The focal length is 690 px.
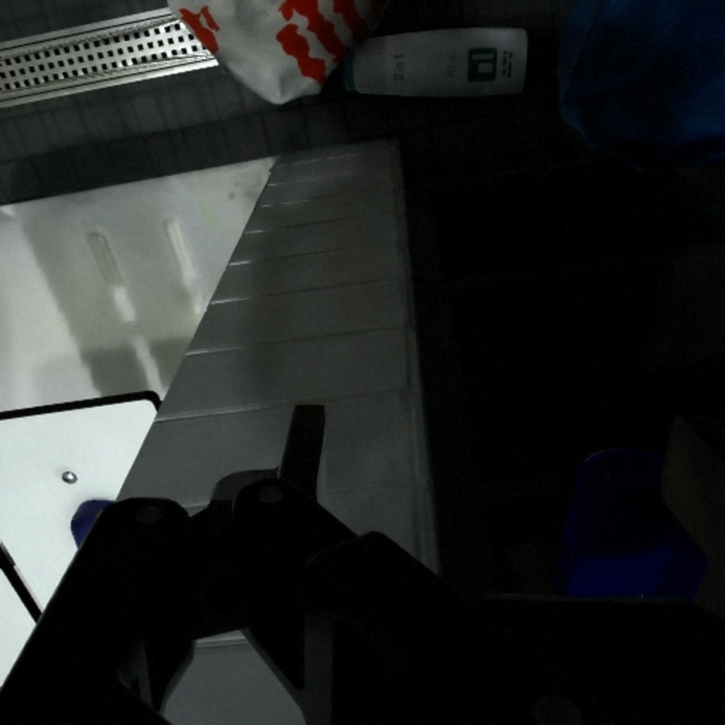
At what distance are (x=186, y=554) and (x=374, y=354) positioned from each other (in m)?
0.309

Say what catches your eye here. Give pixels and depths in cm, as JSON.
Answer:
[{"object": "shampoo bottle", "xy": [387, 67], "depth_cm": 78.5}]

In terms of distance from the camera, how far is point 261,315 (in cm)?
48.4

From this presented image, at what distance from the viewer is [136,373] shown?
1.055 metres

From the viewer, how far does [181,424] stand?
0.380 meters

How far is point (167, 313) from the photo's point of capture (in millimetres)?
1000

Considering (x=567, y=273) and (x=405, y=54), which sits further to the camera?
(x=405, y=54)

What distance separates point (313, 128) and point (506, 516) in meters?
0.642

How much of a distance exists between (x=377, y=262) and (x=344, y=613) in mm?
458

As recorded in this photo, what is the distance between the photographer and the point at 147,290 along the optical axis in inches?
38.68

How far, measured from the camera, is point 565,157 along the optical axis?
87.2cm

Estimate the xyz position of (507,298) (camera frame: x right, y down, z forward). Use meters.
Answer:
(0.118, -0.053, 0.565)

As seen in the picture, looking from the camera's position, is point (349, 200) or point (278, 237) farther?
point (349, 200)

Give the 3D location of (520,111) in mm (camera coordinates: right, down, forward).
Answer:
(192, -306, 845)

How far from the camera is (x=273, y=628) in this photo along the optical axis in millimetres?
116

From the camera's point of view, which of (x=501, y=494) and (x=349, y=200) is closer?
(x=501, y=494)

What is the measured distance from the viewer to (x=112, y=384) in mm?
1067

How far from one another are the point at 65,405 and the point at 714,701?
1.621 feet
